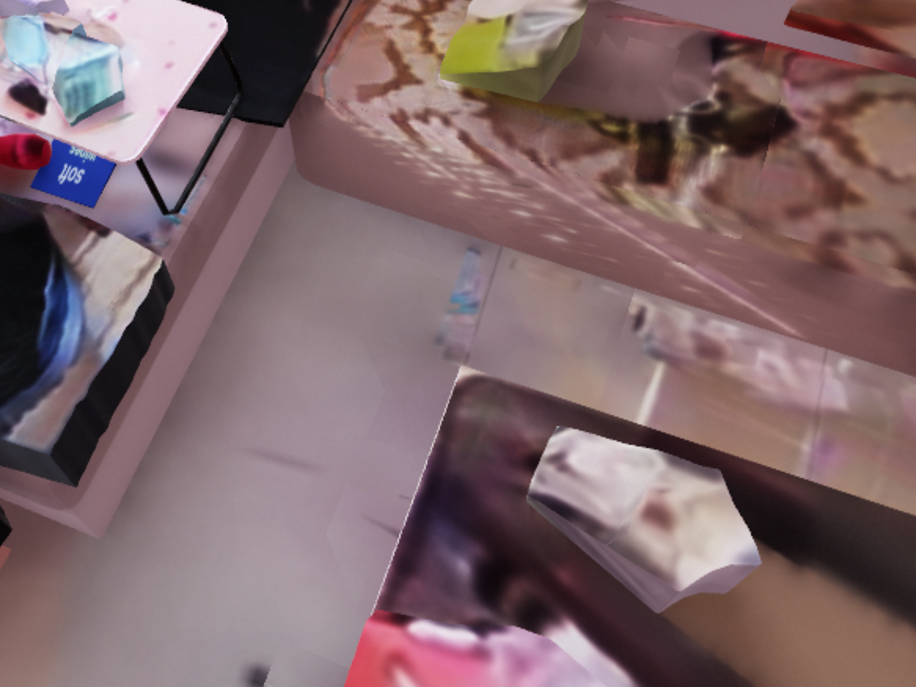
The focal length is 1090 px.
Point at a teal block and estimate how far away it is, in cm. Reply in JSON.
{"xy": [82, 90], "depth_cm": 211.4}
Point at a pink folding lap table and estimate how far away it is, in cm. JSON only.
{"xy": [164, 30], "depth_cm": 221.0}
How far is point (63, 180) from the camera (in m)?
2.335
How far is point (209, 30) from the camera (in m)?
2.205
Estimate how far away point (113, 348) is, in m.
1.982
